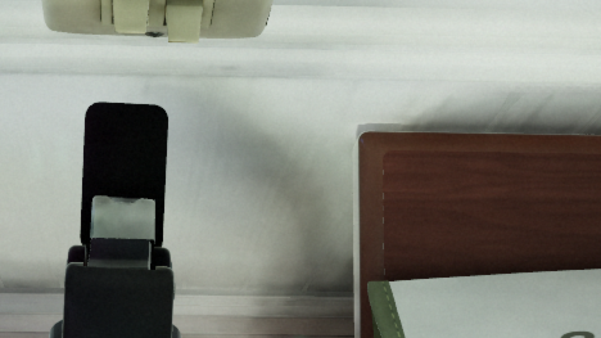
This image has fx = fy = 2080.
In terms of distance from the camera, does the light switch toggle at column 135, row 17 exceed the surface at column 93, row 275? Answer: yep
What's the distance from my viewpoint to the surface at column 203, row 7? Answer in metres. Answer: About 0.613 m from the camera.
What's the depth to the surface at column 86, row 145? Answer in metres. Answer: About 0.545 m.
